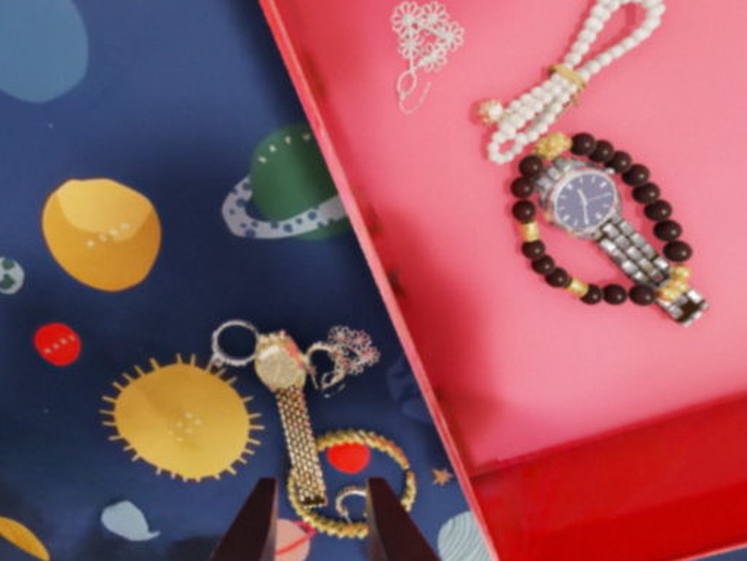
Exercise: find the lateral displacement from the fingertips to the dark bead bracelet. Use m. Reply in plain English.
Relative to the jaws, the side-to-side position of the dark bead bracelet is 0.092 m to the right.

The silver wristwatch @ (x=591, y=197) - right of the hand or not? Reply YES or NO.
YES

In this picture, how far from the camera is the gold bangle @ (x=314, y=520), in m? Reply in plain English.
The depth of the gold bangle @ (x=314, y=520) is 0.192 m.

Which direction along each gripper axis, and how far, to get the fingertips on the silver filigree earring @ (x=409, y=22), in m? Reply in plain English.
The TCP reaches the silver filigree earring @ (x=409, y=22) after a tool-frame translation of 0.029 m to the right, 0.117 m up and 0.067 m forward.

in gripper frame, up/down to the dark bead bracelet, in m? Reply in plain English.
In the wrist view, the vertical jog that puts the tool tip in line with the dark bead bracelet is 0.078 m up.

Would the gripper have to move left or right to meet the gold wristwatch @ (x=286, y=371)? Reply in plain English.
Measured against the claw, the gold wristwatch @ (x=286, y=371) lies left.

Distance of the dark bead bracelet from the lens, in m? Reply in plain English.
The distance between the lens and the dark bead bracelet is 0.136 m.

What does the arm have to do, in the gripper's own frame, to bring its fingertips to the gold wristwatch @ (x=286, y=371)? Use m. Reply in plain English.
Measured from the fingertips in the gripper's frame, the gold wristwatch @ (x=286, y=371) lies 0.013 m to the left, 0.012 m down and 0.067 m forward.

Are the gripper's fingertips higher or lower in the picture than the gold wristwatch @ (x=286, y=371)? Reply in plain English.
The gripper's fingertips are lower in the picture.

